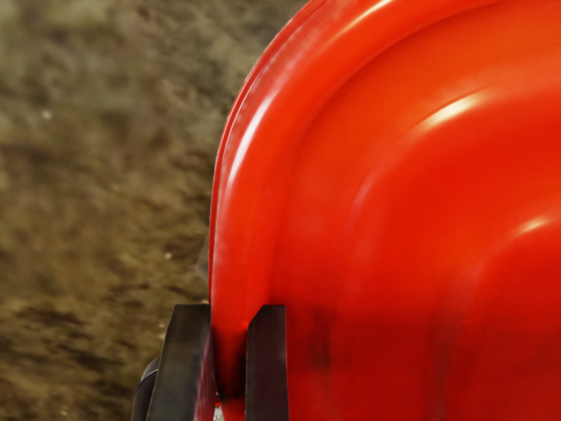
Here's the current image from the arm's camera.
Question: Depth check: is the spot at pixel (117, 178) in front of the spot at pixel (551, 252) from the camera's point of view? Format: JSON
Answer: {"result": false}

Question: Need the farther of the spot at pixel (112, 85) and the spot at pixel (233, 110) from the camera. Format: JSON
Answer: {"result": "spot at pixel (112, 85)"}

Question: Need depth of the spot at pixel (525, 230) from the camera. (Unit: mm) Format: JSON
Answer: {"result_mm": 94}

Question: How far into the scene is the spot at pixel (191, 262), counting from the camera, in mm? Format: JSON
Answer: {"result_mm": 295}

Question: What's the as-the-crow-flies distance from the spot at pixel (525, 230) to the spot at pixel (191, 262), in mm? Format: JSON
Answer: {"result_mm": 219}

